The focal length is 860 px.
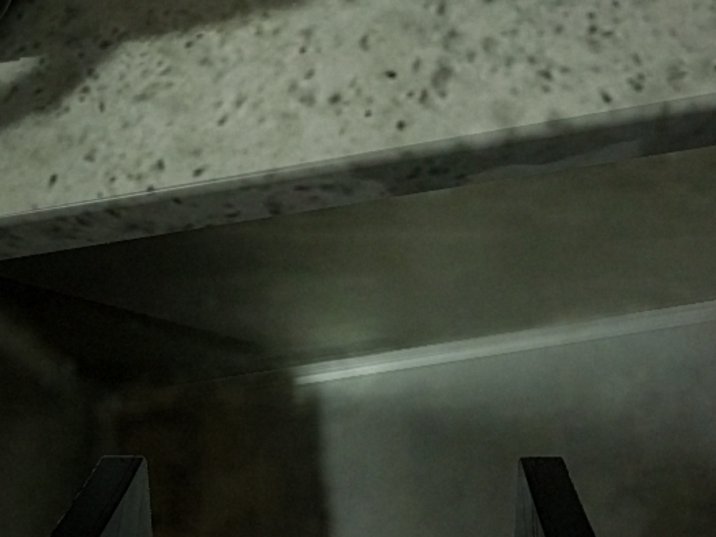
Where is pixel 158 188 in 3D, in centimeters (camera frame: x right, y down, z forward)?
(-5.2, -2.1, 22.8)

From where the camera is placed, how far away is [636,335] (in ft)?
1.139

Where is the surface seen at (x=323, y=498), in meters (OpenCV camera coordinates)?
(-0.013, 0.091, 0.342)

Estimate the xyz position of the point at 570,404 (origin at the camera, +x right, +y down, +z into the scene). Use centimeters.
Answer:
(8.4, 5.4, 34.1)

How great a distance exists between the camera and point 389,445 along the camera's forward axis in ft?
1.136

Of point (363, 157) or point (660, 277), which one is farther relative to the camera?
point (660, 277)

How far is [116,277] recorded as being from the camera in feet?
0.907

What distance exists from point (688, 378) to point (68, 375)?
0.243 metres

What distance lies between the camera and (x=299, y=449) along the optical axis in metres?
0.351

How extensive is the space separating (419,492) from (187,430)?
0.330 ft

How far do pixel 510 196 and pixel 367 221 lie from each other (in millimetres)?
43

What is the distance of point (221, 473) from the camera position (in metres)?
0.353

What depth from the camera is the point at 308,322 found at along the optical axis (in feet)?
1.076

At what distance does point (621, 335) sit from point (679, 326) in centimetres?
2.3

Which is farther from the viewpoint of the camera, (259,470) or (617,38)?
(259,470)

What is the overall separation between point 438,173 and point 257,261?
0.074m

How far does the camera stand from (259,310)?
1.025ft

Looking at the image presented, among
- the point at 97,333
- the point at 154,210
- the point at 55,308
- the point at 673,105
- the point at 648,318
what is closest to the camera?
the point at 673,105

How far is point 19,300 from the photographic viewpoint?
28.5 centimetres

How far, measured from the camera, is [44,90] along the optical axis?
0.811 ft

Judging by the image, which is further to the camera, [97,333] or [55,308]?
[97,333]

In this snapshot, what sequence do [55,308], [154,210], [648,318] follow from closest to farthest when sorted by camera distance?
[154,210], [55,308], [648,318]

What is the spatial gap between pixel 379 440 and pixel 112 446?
0.113 metres
